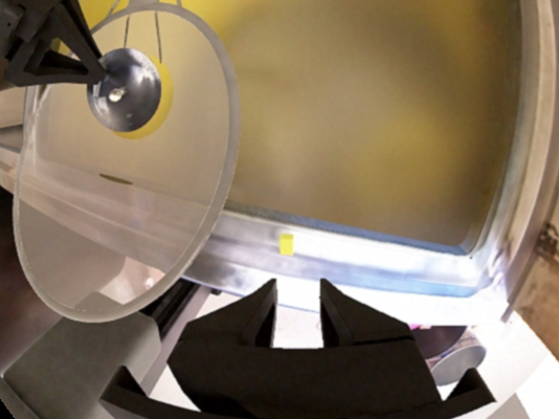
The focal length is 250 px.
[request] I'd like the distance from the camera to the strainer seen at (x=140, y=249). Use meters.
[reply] Its depth is about 0.168 m.
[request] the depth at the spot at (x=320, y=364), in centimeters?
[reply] Maybe 5.5 cm.
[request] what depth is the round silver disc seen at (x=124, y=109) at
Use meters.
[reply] 0.184 m, roughly.
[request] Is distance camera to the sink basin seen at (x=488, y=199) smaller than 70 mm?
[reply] No.
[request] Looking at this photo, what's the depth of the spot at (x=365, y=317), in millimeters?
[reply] The camera is 73 mm from the spot at (x=365, y=317).
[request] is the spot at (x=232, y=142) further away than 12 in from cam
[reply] No.
